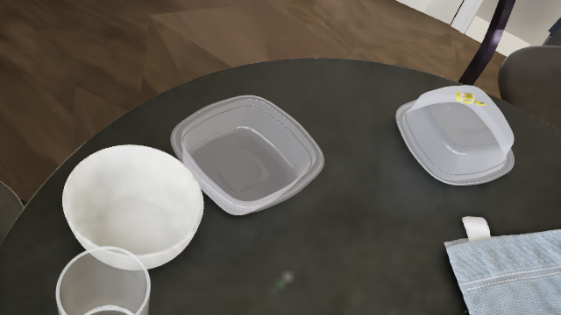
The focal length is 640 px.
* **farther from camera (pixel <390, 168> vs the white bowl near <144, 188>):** pixel <390, 168>
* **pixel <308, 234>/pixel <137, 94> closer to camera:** pixel <308, 234>
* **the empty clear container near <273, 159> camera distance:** 92.6cm
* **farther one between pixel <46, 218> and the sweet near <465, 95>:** the sweet near <465, 95>
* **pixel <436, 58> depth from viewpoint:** 231.9cm
